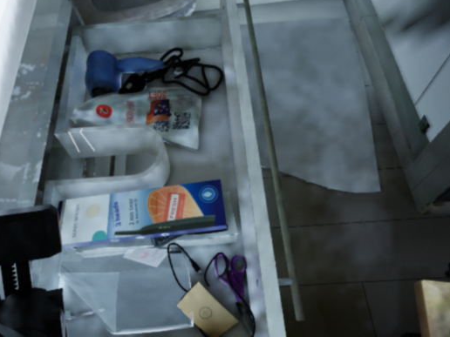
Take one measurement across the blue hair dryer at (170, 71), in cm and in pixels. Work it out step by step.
True size ≈ 29.9 cm
Opposite edges: (85, 73), (222, 70)
Apparent size = √((222 - 85)² + (73 - 70)²) = 137 px
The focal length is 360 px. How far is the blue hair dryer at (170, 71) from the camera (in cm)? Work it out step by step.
Distance from the camera = focal length · true size / apparent size = 360 · 29.9 / 137 = 78.6 cm
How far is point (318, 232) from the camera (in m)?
1.244
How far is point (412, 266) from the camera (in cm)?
115.8
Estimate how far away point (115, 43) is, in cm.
84.8
